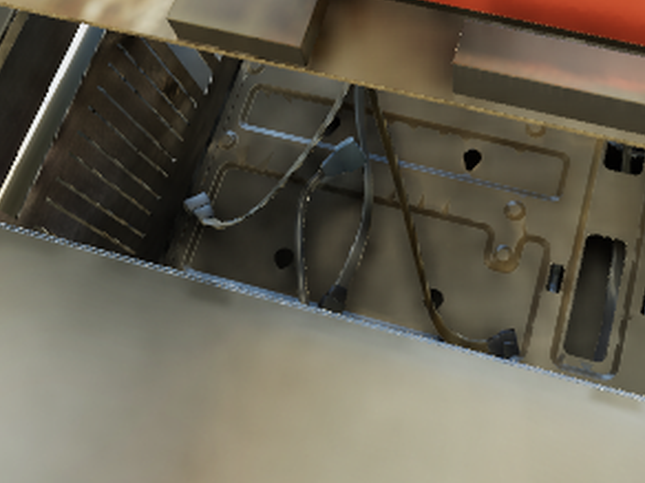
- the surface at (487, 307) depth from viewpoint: 392 millimetres
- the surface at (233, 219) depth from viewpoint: 429 millimetres
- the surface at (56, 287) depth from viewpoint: 237 millimetres
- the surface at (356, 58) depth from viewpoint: 181 millimetres
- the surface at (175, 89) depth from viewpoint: 398 millimetres
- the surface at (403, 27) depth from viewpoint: 182 millimetres
